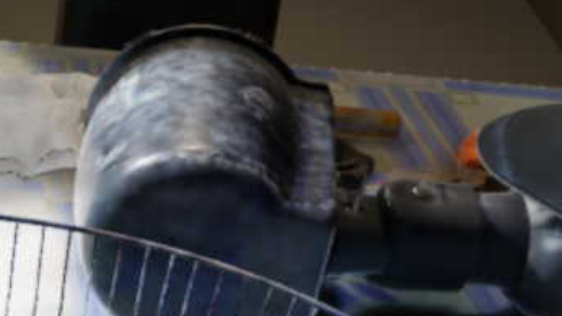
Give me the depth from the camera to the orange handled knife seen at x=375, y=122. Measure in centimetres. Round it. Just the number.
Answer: 130
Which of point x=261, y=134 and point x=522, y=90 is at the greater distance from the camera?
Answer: point x=522, y=90
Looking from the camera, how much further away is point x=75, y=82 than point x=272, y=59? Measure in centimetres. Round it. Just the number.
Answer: 19
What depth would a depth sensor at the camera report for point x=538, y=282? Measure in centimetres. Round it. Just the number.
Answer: 104
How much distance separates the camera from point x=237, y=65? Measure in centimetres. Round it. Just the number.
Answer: 103
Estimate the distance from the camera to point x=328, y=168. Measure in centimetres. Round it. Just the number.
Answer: 99
